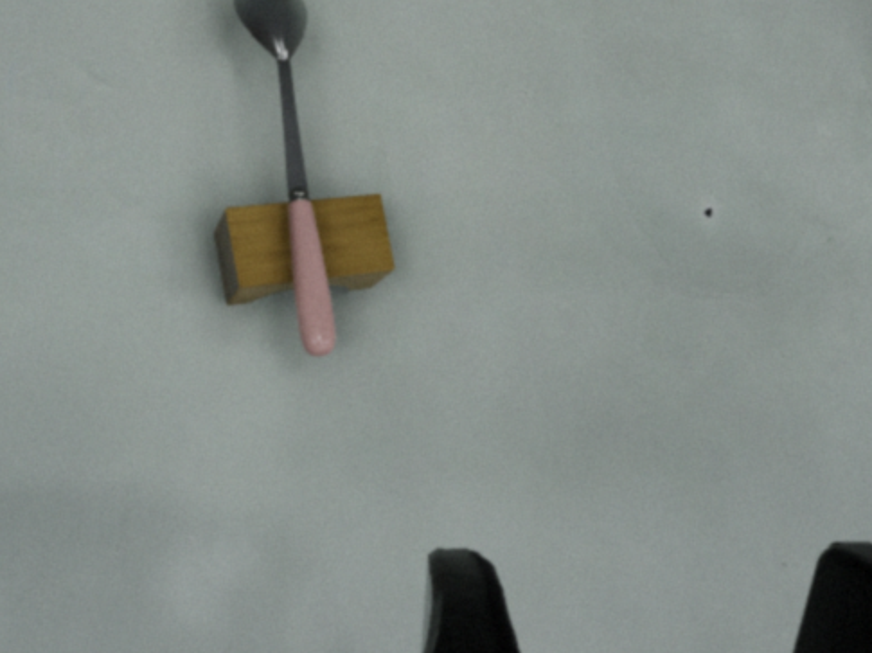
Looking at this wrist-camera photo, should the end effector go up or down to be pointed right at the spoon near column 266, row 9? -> Up.
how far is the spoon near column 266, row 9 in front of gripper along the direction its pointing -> 26.7 cm.
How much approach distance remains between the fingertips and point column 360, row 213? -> 24.6 cm.
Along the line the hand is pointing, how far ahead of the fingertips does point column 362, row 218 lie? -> 24.5 cm.
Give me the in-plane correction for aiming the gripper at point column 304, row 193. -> Left by 4.0 cm, up by 0.8 cm.
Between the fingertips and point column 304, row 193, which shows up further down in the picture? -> The fingertips.
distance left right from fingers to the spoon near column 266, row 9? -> Left by 5.2 cm.
